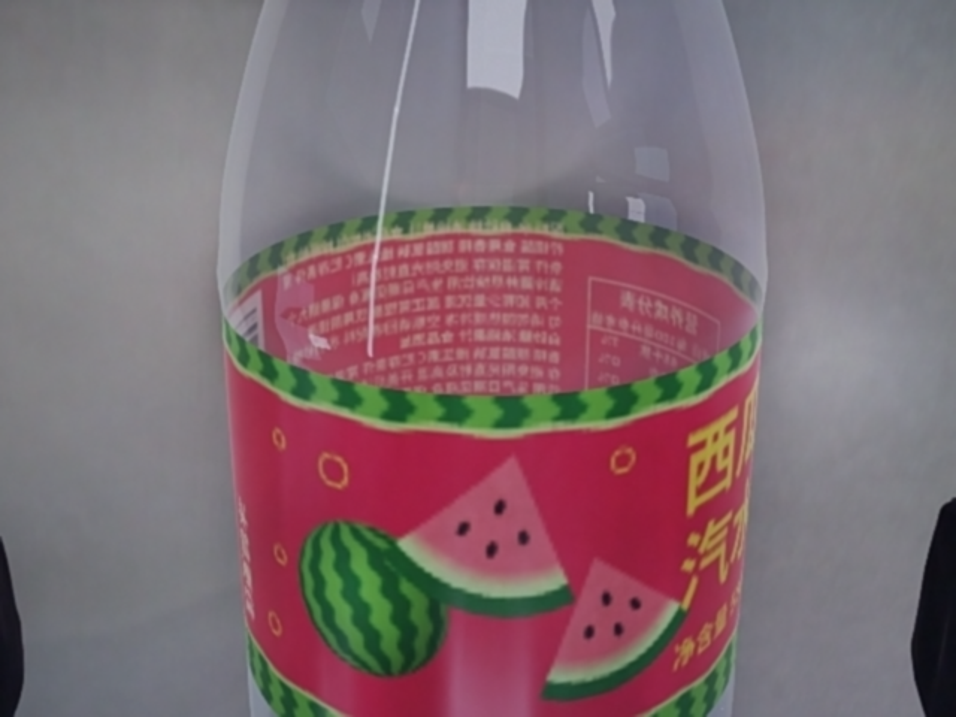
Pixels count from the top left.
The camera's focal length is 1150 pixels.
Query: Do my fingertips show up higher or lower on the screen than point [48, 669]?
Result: Higher.
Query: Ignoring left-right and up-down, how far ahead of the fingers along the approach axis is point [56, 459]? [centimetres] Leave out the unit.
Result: 4.4
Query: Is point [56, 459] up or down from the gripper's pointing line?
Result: down
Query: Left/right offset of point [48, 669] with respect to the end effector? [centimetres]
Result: left by 6.7
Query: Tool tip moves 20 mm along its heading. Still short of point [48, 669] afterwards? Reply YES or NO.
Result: YES.
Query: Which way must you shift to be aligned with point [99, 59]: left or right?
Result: left
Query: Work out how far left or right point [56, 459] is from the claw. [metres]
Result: left by 0.060
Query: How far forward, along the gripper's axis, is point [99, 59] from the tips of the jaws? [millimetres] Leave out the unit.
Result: 47
